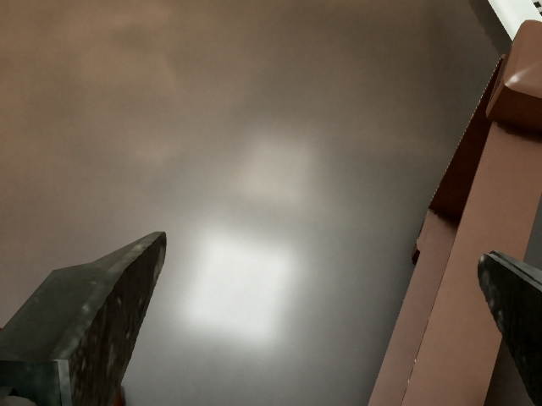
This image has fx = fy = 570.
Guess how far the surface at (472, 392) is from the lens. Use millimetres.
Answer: The surface at (472, 392) has a depth from the camera of 185 millimetres.
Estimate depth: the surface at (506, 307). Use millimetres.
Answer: The surface at (506, 307) lies at roughly 116 millimetres from the camera.
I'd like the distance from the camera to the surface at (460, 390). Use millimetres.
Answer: The surface at (460, 390) appears at a camera distance of 185 millimetres.
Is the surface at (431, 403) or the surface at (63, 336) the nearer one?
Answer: Measured from the camera, the closer of the surface at (431, 403) and the surface at (63, 336) is the surface at (63, 336).
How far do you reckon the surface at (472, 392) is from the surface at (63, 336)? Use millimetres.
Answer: Straight-line distance, the surface at (472, 392) to the surface at (63, 336): 148 millimetres.
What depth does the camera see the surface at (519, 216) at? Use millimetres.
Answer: From the viewpoint of this photo, the surface at (519, 216) is 208 millimetres away.
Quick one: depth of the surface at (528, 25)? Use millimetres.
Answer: The distance from the camera to the surface at (528, 25) comes out to 212 millimetres.
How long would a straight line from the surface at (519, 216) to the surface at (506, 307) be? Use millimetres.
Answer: Taking depth into account, the surface at (519, 216) and the surface at (506, 307) are 102 millimetres apart.
